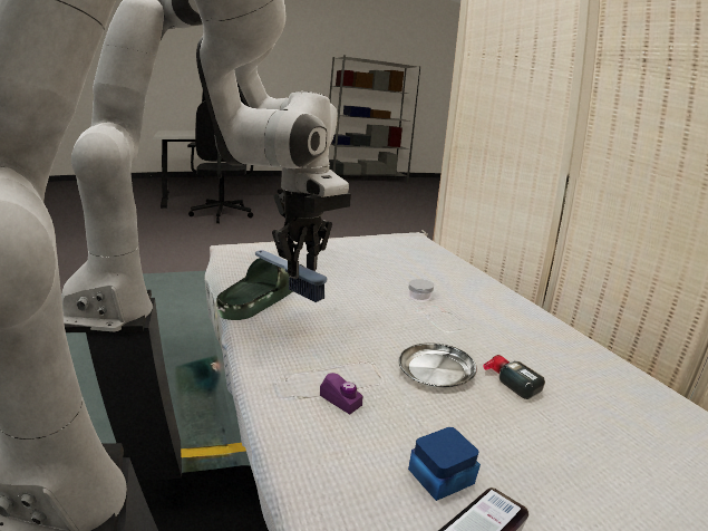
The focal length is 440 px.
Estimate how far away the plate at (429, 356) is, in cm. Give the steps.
True size ≈ 14.1 cm
Opposite edges: (399, 359), (477, 372)
Size in the image = √((477 − 399)² + (372 − 359)²) = 79 px
Distance = focal length × true size ÷ size in the image = 440 × 14.1 ÷ 79 = 78.5 cm
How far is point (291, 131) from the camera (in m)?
0.651
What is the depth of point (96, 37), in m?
0.287
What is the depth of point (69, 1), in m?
0.241
